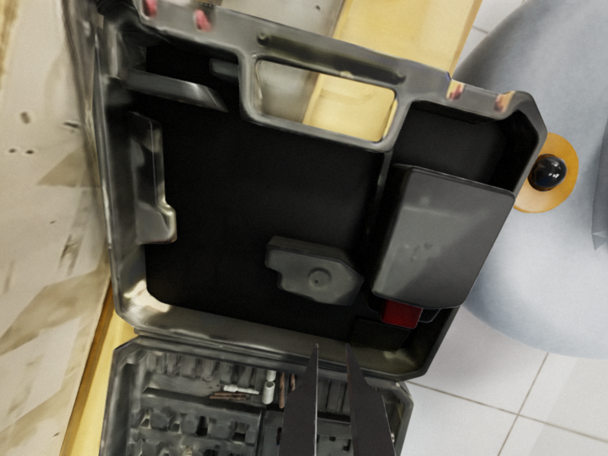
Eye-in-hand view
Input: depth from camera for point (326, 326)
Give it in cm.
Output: Point (326, 326) sits about 23.9 cm away.
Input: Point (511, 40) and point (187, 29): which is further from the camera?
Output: The more distant is point (511, 40).
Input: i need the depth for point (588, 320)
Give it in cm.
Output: Point (588, 320) sits about 25.8 cm away.
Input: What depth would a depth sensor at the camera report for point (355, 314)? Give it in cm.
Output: It's roughly 23.0 cm from the lens.
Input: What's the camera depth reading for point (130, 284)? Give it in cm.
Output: Point (130, 284) sits about 22.8 cm away.
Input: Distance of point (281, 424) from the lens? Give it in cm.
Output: Its depth is about 25.0 cm.
